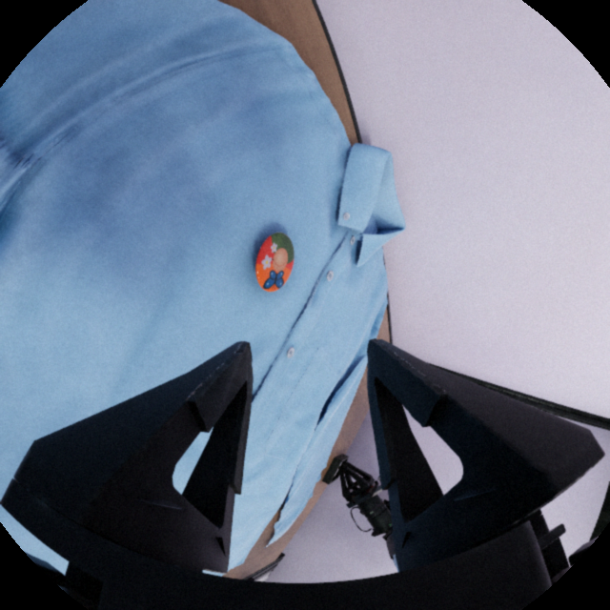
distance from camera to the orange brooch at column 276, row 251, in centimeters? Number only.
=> 17.5
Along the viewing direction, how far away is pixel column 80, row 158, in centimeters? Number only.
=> 6.6
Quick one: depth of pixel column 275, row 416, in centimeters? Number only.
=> 25.3
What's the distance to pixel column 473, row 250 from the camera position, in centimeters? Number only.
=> 33.3
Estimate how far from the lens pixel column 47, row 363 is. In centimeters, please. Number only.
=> 7.2
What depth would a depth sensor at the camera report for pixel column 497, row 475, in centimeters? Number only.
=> 2.6
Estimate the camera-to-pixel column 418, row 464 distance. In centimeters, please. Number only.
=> 6.3
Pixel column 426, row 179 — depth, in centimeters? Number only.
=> 28.9
